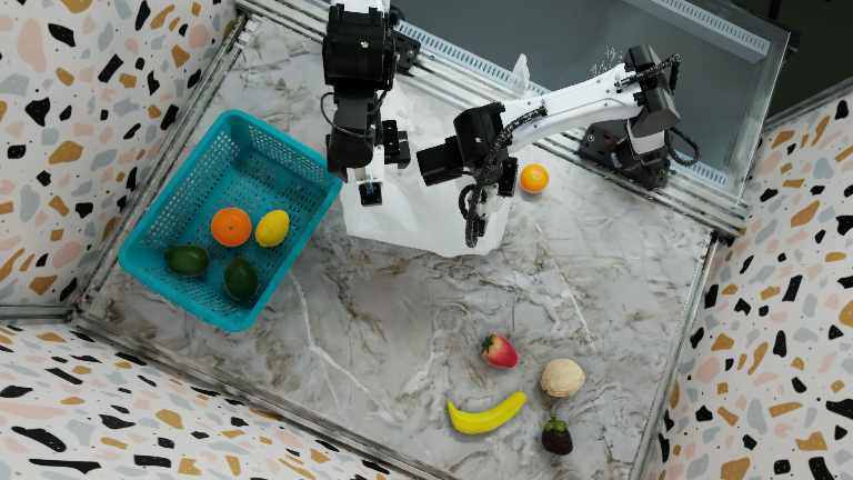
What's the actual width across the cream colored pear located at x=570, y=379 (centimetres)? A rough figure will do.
8
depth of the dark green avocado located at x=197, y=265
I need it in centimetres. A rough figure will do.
84
